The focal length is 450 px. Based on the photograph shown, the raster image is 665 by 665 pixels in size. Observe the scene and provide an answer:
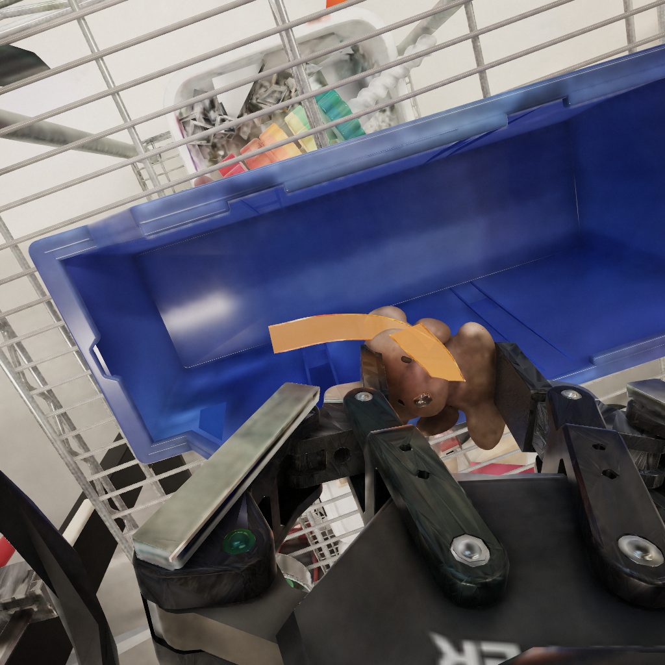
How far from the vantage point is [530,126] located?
29.2cm

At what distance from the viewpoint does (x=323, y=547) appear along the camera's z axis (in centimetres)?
40.9

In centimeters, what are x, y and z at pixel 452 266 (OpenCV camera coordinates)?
(8.8, -4.9, 33.5)

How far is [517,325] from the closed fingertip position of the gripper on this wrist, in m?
0.127

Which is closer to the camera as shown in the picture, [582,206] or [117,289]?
[117,289]

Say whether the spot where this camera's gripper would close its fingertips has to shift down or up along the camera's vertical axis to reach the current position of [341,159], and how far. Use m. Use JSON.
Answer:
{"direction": "up", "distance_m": 0.080}

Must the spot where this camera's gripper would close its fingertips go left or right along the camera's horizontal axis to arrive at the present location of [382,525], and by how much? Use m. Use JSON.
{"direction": "left", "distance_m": 0.029}

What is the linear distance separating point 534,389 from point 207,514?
0.096 meters

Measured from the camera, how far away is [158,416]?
28.8cm

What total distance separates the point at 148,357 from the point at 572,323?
0.258 metres

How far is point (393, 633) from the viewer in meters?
0.065

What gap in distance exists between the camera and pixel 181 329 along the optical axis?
1.069 feet

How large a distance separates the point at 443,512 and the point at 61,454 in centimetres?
35.4

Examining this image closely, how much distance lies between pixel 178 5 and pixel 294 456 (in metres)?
1.026

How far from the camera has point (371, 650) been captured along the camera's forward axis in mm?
63

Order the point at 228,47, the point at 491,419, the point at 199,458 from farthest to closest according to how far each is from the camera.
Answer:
the point at 199,458
the point at 228,47
the point at 491,419

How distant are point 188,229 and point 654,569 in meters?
0.265

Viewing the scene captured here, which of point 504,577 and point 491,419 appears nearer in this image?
point 504,577

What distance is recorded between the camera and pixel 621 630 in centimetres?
6.4

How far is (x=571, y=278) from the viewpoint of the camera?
30.7 cm

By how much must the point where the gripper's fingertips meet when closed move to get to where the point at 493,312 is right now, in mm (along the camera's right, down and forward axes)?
(66, -26, 124)

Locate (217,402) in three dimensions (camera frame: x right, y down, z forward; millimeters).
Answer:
(-74, 45, 292)

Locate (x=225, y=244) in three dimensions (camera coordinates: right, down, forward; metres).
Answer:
(-0.073, -0.060, 0.311)

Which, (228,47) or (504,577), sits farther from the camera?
(228,47)

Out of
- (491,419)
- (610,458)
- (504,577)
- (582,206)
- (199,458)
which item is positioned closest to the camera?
(504,577)

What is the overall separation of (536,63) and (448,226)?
0.892 metres

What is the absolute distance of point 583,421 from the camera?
11.0cm
